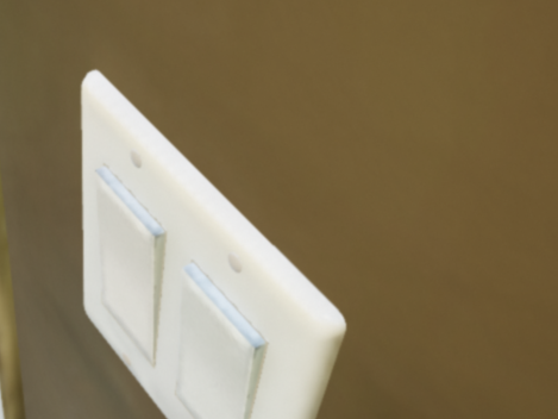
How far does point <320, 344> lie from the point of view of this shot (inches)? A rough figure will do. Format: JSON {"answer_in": 8}
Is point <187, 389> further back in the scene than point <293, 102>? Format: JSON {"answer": true}
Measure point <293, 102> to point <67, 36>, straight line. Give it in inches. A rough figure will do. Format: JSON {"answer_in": 4}
